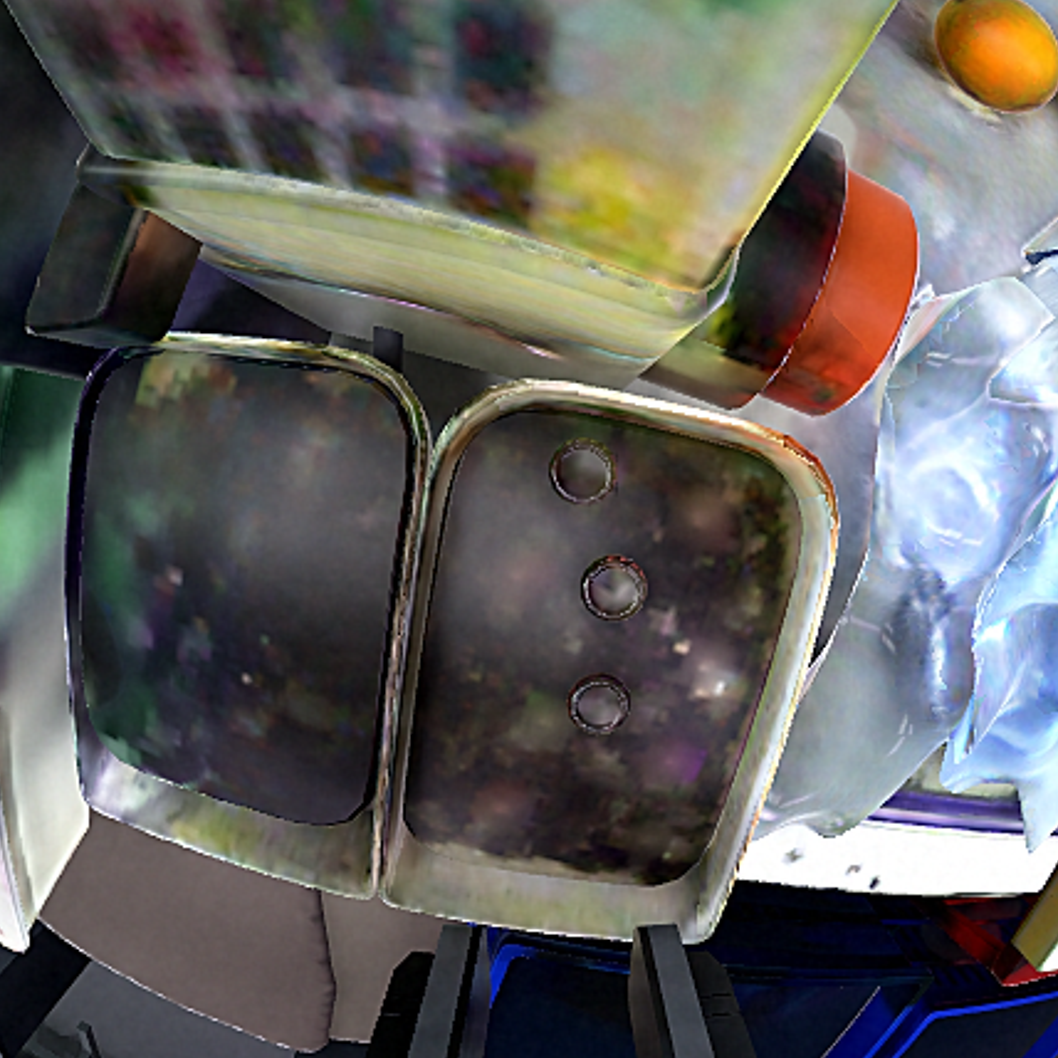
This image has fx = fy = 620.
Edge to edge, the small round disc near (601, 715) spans 14 millimeters.
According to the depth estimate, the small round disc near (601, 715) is 131 millimeters from the camera.
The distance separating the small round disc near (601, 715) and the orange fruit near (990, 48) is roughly 320 millimeters.
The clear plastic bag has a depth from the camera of 181 millimeters.
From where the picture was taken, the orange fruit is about 158 millimeters away.
